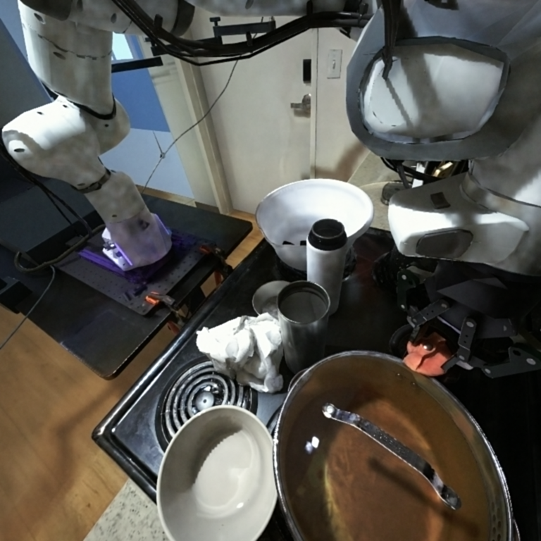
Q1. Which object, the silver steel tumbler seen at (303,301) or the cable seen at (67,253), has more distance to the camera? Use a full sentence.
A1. Of the silver steel tumbler seen at (303,301) and the cable seen at (67,253), the more distant from the viewpoint is the cable.

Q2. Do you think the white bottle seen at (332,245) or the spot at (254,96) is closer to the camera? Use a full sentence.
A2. The white bottle seen at (332,245) and the spot at (254,96) differ in depth, and the closer of them is the white bottle seen at (332,245).

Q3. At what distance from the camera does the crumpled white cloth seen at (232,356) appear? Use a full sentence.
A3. The distance between the lens and the crumpled white cloth seen at (232,356) is 16.5 in.

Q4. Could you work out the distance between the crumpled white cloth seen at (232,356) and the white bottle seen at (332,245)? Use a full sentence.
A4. Measured in 3D, the distance from the crumpled white cloth seen at (232,356) to the white bottle seen at (332,245) is 9.7 in.

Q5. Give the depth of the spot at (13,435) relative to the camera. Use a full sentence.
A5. Along the camera's viewing axis, the spot at (13,435) is 51.6 in out.

